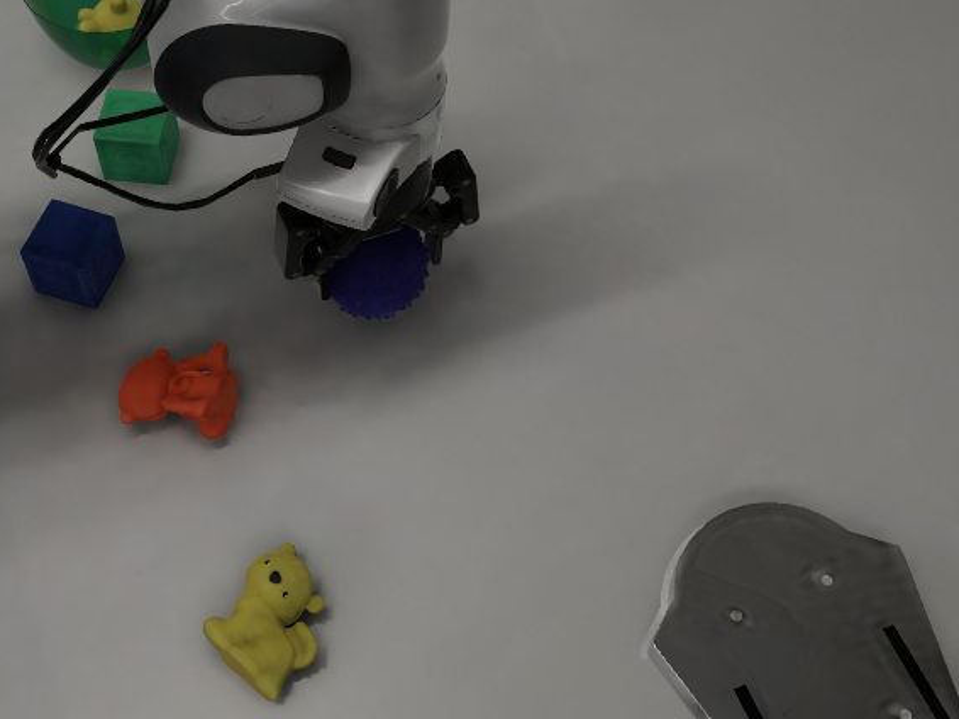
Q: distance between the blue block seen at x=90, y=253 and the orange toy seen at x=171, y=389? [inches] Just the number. 5.0
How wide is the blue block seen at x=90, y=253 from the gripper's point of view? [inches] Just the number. 3.0
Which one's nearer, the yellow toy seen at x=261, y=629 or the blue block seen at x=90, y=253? yellow toy
